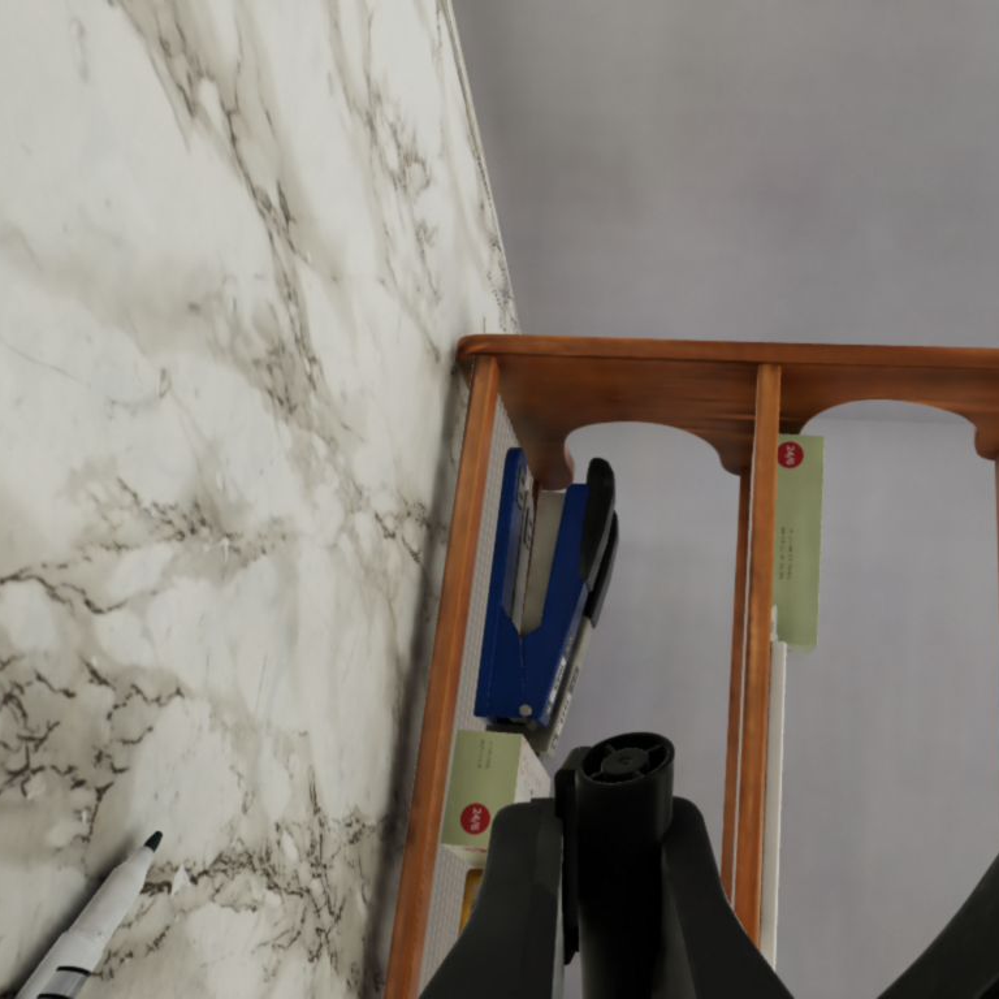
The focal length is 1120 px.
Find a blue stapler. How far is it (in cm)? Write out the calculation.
Pixel: (557, 570)
Edges: (529, 728), (558, 493)
Size in pixels = √((558 − 529)² + (728 − 493)²) = 237 px
Physical size ≈ 12.8 cm
Depth = focal length × physical size ÷ size in pixels = 1120 × 12.8 ÷ 237 = 60.5 cm
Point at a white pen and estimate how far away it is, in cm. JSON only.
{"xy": [112, 905], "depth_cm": 25.4}
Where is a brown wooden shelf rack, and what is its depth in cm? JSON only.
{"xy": [527, 383], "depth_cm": 57.9}
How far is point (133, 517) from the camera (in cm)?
27.0
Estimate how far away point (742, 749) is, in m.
0.473
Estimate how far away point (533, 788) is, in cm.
57.3
